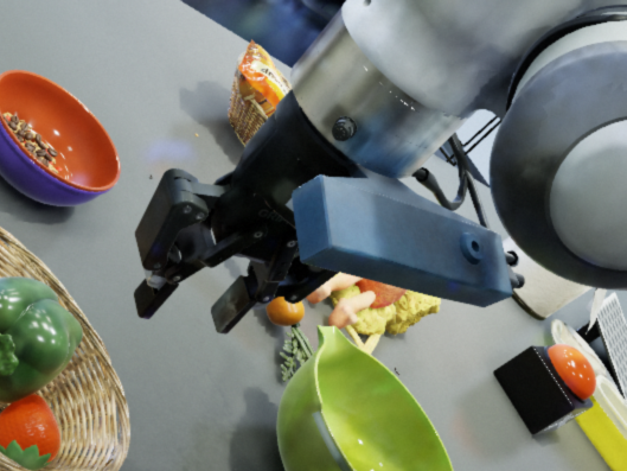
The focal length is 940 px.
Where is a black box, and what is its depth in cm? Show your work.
Pixel: (528, 377)
Edges: (513, 406), (587, 360)
Span in pixels = √((587 − 513)² + (406 − 360)²) = 87 px
Real span ≈ 12.6 cm
Depth = focal length × real span ÷ span in pixels = 940 × 12.6 ÷ 87 = 136.1 cm
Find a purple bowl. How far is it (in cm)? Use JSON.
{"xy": [16, 163], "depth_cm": 77.6}
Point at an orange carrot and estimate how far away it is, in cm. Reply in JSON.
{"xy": [292, 314], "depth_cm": 97.2}
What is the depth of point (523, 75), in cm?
44.2
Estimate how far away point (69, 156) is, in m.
0.887
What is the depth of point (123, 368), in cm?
76.6
